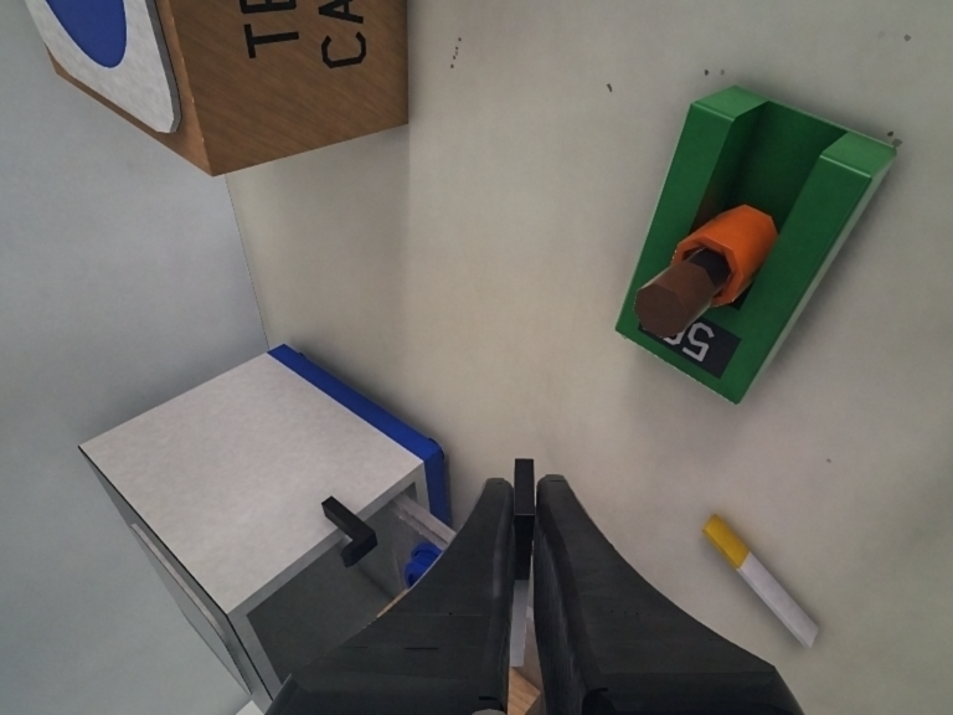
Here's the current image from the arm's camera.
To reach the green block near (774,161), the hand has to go right.
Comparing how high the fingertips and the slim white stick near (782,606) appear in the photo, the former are higher.
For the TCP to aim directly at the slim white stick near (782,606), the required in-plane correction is 13 centimeters right and 13 centimeters down.
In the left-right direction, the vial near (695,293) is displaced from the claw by 5 centimeters right.
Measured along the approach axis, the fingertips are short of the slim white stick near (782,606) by 12 centimeters.
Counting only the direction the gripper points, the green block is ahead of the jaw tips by 9 centimeters.
